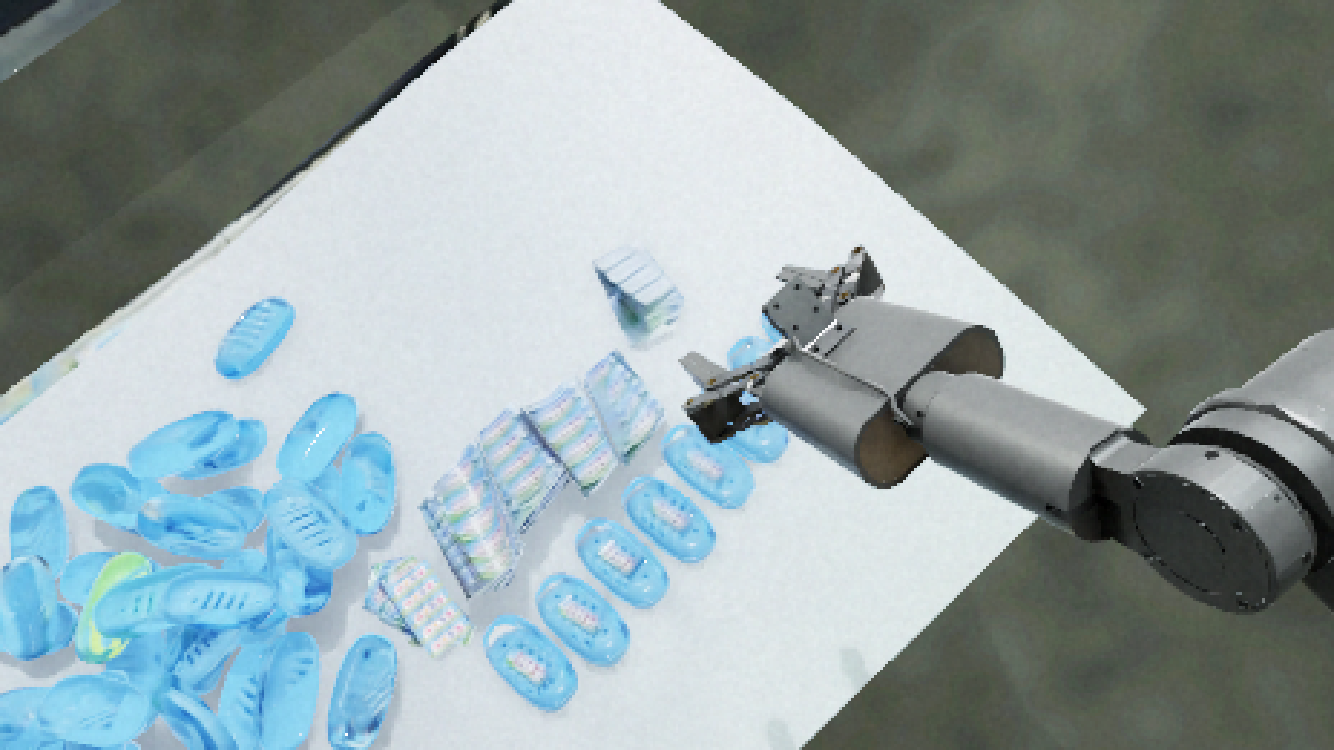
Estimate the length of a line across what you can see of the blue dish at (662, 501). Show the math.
Actual size ≈ 10.9 cm
Opposite edges: (632, 482), (707, 557)
Apparent size = sqrt((707 - 632)^2 + (557 - 482)^2) = 106 px
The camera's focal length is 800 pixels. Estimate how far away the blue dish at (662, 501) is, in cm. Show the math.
Distance = focal length * actual size / apparent size = 800 * 10.9 / 106 = 82.3 cm
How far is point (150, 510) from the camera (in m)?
0.838
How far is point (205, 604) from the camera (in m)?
0.798
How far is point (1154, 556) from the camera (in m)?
0.292
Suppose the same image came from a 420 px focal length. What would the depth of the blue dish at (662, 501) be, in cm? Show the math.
Distance = focal length * actual size / apparent size = 420 * 10.9 / 106 = 43.2 cm
